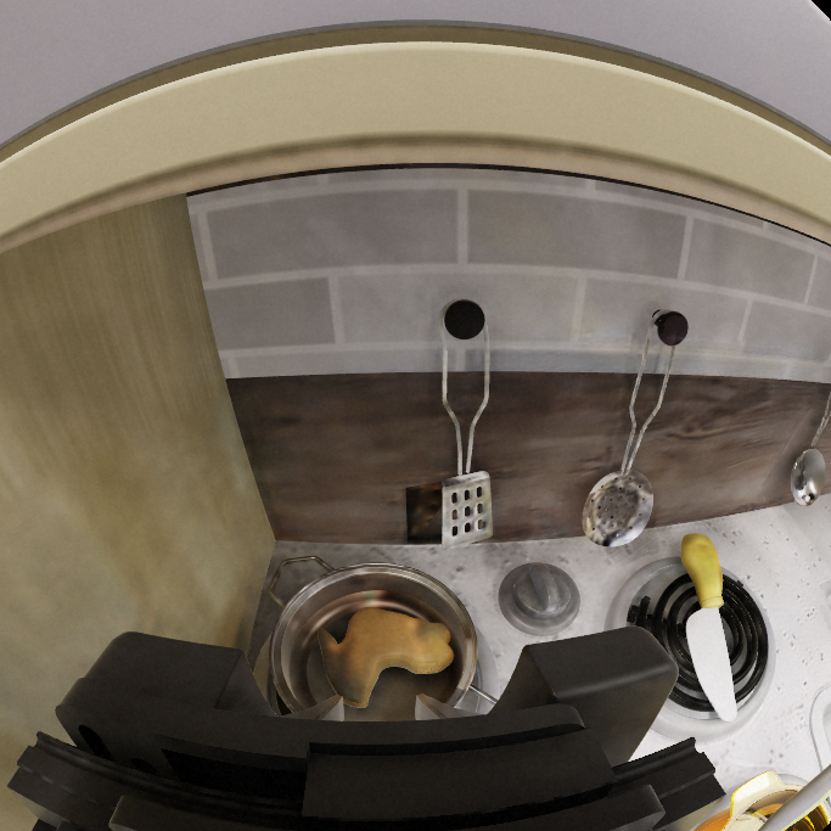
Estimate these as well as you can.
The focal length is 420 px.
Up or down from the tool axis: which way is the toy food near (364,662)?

down

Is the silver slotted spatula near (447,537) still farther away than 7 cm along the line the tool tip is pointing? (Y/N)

Y

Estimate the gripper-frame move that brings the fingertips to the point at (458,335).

3.4 cm right, then 13.1 cm up, then 6.7 cm forward

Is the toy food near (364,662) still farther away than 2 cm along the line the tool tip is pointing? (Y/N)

Y

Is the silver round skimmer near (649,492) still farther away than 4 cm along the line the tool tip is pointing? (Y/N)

Y

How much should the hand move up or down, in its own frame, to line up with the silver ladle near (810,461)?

5.4 cm up

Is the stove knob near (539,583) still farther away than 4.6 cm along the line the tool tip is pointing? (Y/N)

Y

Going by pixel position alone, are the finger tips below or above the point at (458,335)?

below

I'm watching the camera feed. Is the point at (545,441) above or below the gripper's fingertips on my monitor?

above

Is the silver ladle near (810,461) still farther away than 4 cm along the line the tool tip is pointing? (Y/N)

Y

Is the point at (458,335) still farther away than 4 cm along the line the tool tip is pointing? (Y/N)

Y

